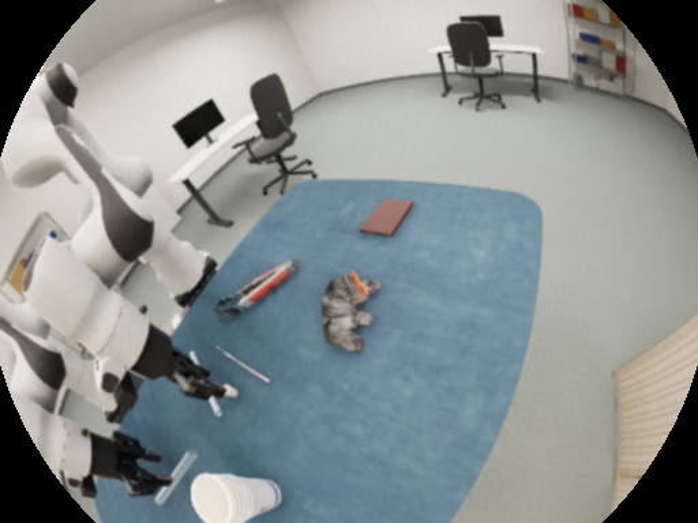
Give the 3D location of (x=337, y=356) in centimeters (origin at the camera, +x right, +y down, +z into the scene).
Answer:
(-1.9, 15.3, 38.5)

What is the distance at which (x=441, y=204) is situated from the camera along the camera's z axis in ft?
1.705

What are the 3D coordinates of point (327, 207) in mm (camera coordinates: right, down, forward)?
(-56, -142, 652)

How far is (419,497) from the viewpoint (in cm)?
21.0

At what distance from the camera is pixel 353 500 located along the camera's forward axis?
0.753 ft

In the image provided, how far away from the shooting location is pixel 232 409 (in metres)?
0.373

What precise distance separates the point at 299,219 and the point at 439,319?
45.2 centimetres

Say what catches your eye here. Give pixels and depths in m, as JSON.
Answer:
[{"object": "paper cup", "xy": [220, 499], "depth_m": 0.200}, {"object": "clear tube", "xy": [188, 459], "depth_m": 0.300}, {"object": "gray glove", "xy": [341, 318], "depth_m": 0.403}]

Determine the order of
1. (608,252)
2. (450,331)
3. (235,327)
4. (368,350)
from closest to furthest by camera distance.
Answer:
1. (450,331)
2. (368,350)
3. (235,327)
4. (608,252)

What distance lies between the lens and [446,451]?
241 mm

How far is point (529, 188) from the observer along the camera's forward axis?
1393mm

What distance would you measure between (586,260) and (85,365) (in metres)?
2.167

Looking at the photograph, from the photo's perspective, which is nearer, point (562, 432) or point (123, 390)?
point (123, 390)

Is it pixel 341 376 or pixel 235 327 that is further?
pixel 235 327

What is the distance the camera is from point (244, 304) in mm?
508

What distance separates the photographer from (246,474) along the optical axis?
284mm

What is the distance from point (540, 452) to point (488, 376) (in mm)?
854

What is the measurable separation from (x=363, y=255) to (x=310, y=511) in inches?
18.47
